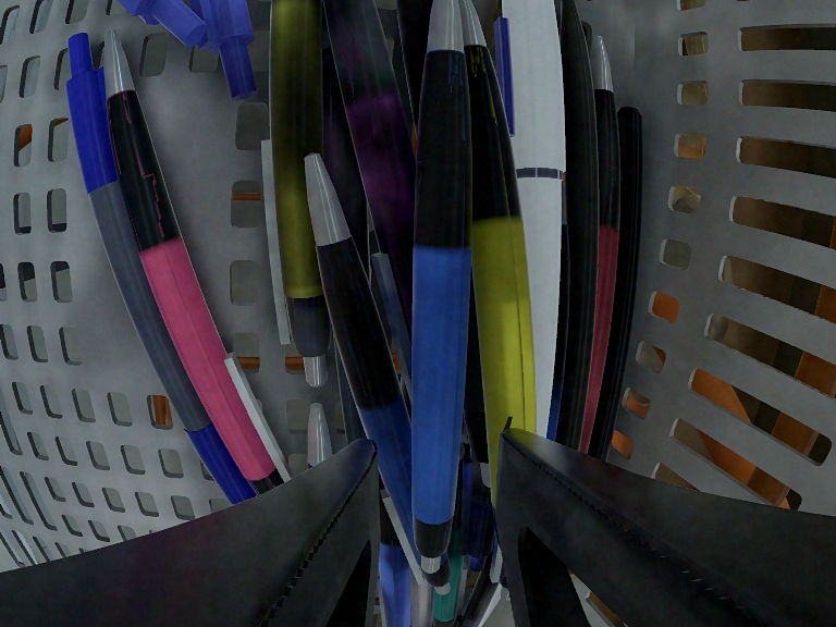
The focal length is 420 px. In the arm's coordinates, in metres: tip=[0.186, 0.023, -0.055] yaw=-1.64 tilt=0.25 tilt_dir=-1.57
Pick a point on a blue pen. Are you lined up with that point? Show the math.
Blue pen: at (236, 32)
Spot straight below the gripper: (417, 425)
Gap right in the image ≈ -0.034 m
Gap up in the image ≈ 0.081 m
Image right, in the arm's axes = (cos(yaw), sin(yaw)) = (cos(-1.64), sin(-1.64)) = (-0.069, -0.998)
Image up, in the arm's axes = (-sin(yaw), cos(yaw)) = (0.998, -0.069)
Move = gap right · image right + gap up · image up = -0.034 · (-0.069, -0.998) + 0.081 · (0.998, -0.069) = (0.083, 0.028) m
New position = tip + move = (0.186, 0.023) + (0.083, 0.028) = (0.269, 0.051) m
Distance to move = √(0.083² + 0.028²) = 0.088 m
Lined up (within 0.02 m)? 0.088 ≥ 0.02, so no
